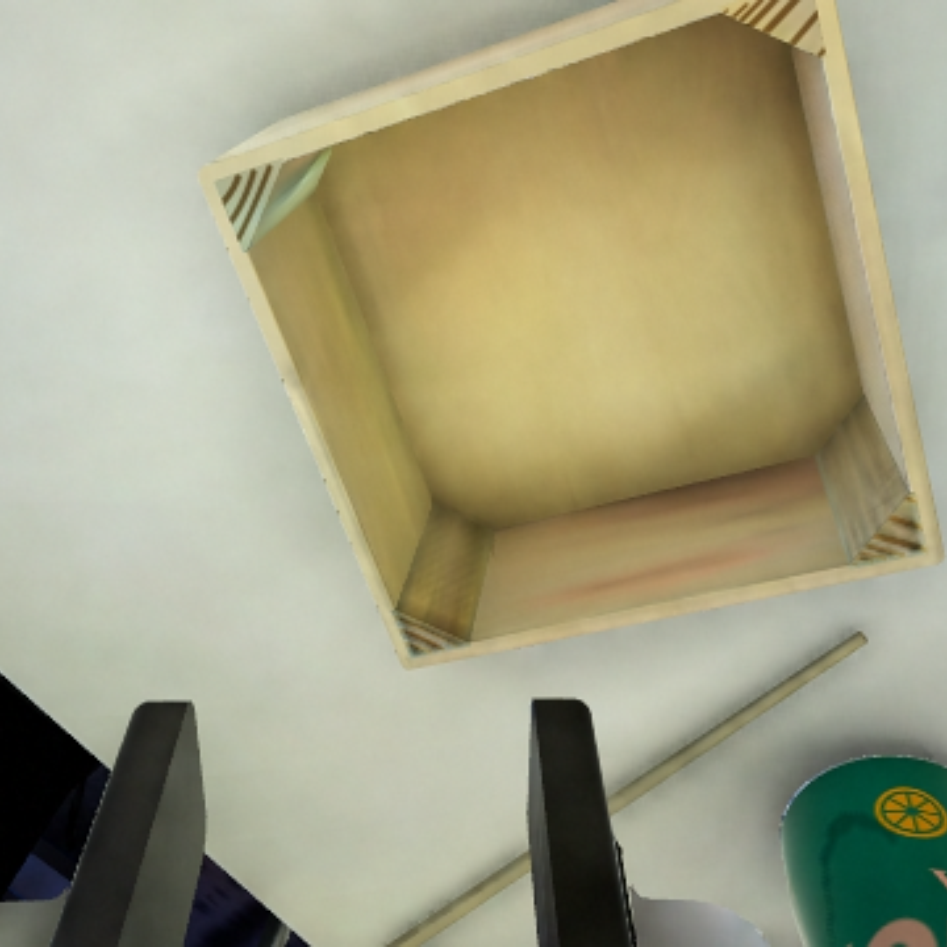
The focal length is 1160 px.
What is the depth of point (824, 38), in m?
0.21
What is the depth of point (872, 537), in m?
0.26
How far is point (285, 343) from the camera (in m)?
0.26
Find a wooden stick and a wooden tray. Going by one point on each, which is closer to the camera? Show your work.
Wooden stick: pixel (669, 769), depth: about 36.3 cm
Wooden tray: pixel (485, 340), depth: about 31.4 cm
Depths: 31.4 < 36.3
Closer to the camera: wooden tray
